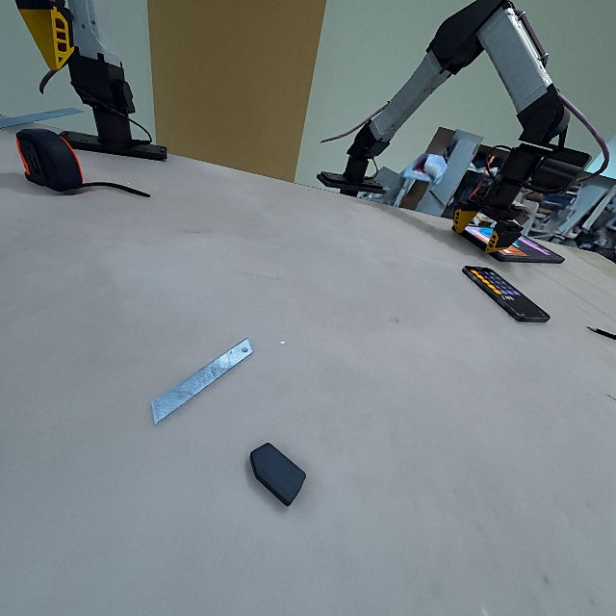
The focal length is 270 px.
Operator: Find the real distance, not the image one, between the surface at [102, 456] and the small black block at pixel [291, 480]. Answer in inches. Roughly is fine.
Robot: 5
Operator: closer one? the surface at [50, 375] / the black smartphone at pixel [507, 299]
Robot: surface at [50, 375]
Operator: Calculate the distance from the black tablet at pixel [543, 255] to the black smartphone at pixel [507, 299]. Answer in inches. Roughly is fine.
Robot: 15
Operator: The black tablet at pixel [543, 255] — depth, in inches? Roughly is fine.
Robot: 28
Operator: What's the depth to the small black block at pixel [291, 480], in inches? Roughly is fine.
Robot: 7
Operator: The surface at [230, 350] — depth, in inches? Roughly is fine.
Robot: 10
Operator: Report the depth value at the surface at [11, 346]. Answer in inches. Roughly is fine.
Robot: 9
